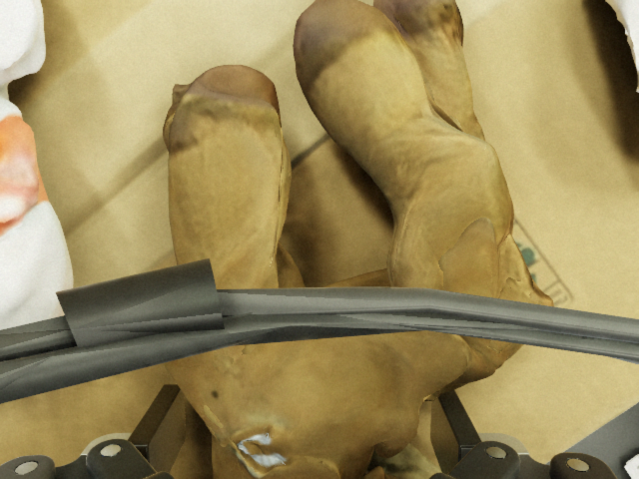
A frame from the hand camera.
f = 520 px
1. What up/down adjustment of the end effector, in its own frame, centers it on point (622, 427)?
Down: 17.0 centimetres
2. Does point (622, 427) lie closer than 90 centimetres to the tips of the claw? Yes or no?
Yes
